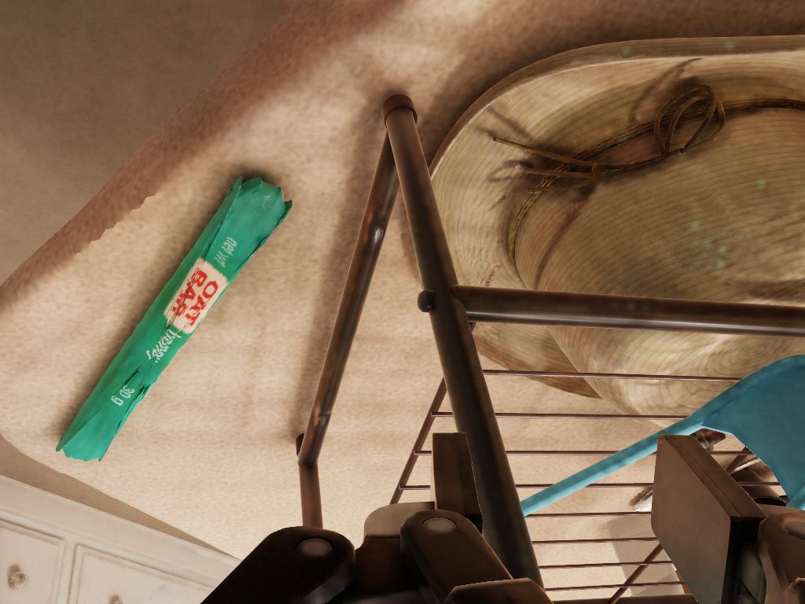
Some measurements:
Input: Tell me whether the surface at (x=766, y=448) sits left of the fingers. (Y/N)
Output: N
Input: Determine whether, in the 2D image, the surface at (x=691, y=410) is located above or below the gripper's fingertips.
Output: above
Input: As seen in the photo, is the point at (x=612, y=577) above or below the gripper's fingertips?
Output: below
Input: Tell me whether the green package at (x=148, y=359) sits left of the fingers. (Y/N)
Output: Y
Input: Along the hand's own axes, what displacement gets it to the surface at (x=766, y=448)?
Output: right by 0.101 meters, down by 0.044 meters, forward by 0.117 meters
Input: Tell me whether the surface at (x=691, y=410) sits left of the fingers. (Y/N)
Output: N
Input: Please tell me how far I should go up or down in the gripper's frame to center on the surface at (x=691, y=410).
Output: down by 0.083 meters
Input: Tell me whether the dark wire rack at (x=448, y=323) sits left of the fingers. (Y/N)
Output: Y
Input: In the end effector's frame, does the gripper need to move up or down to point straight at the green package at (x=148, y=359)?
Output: down
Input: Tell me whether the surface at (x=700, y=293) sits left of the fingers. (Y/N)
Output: N
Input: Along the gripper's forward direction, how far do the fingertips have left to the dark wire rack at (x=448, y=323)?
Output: 0.135 meters
